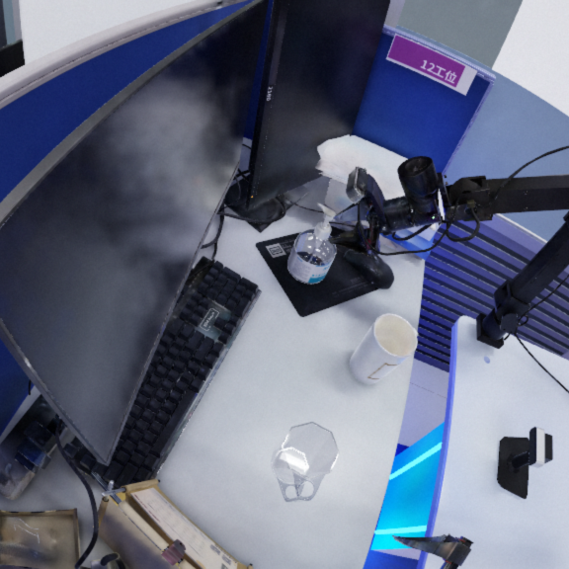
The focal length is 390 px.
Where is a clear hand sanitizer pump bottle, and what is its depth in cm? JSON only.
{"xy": [302, 268], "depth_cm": 76.0}
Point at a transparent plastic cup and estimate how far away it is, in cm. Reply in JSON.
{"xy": [291, 458], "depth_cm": 56.6}
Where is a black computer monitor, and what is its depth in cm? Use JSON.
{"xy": [126, 208], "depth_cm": 27.6}
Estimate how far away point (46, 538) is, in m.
0.43
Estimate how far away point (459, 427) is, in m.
0.65
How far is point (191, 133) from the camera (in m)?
0.38
